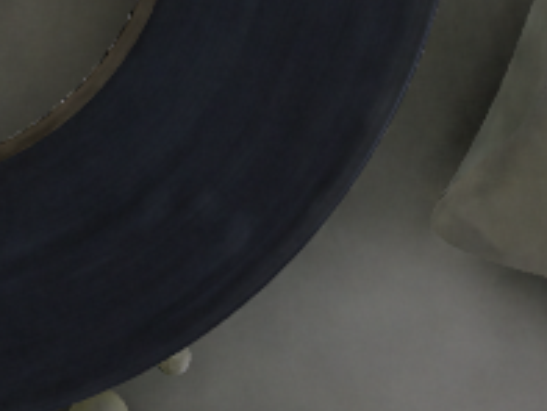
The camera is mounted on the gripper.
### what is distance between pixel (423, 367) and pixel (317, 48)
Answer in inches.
Best guess: 3.8 inches.

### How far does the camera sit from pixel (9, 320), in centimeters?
Estimated at 10.2 centimeters.

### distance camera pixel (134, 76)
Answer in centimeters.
Approximately 10.2 centimeters.

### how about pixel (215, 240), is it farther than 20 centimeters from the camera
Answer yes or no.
no

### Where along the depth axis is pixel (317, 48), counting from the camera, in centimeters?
The depth is 10.7 centimeters.

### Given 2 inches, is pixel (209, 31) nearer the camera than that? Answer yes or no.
no

